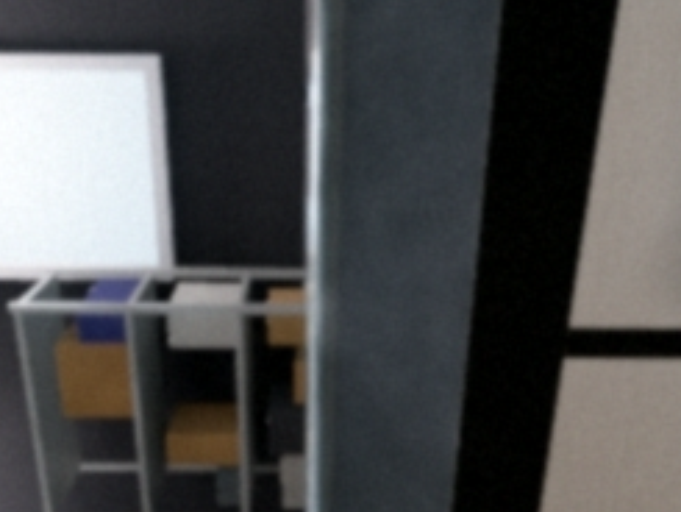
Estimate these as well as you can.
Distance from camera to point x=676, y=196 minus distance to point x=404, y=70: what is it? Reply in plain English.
117.4 cm.
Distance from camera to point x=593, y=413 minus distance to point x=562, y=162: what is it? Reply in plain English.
145.3 cm.
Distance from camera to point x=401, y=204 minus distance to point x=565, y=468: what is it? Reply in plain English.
-166.2 cm.
